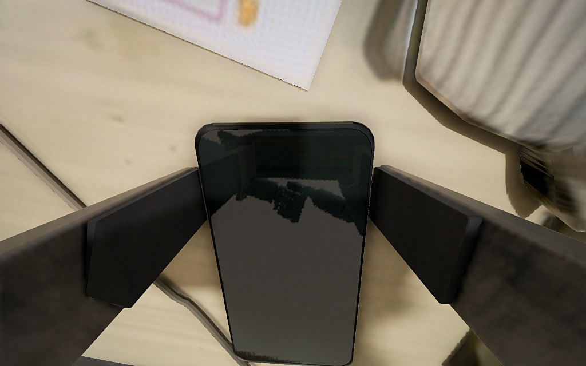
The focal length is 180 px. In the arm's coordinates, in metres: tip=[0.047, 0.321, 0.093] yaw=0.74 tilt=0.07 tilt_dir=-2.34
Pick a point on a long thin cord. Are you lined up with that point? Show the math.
Long thin cord: at (36, 165)
Going straight down, the gripper lands at: (288, 191)
Error right in the image ≈ -0.139 m
Error up in the image ≈ 0.016 m
Image right, in the arm's axes = (cos(yaw), sin(yaw)) = (cos(0.74), sin(0.74)) = (0.738, 0.674)
Image up, in the arm's axes = (-sin(yaw), cos(yaw)) = (-0.674, 0.738)
Move = error right × image right + error up × image up = -0.139 × (0.738, 0.674) + 0.016 × (-0.674, 0.738) = (-0.113, -0.082) m
New position = tip + move = (0.047, 0.321) + (-0.113, -0.082) = (-0.066, 0.239) m
Length of the move = √((-0.113)² + (-0.082)²) = 0.140 m
Lined up (within 0.02 m)? 0.140 ≥ 0.02, so no
